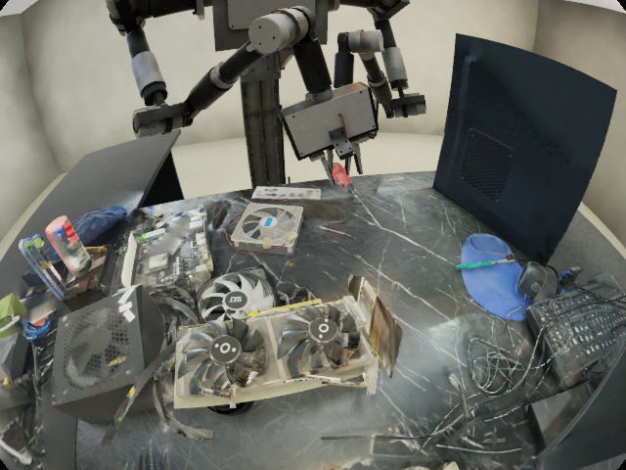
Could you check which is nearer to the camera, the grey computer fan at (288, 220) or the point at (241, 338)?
the point at (241, 338)
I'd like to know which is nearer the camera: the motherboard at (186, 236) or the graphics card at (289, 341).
the graphics card
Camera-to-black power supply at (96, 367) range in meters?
0.212 m
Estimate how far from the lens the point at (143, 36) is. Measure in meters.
0.451 m
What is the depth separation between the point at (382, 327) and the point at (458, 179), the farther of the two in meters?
0.300 m
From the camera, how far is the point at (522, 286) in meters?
0.388 m
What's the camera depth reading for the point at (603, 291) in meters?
0.348 m
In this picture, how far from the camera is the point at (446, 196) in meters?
0.646 m
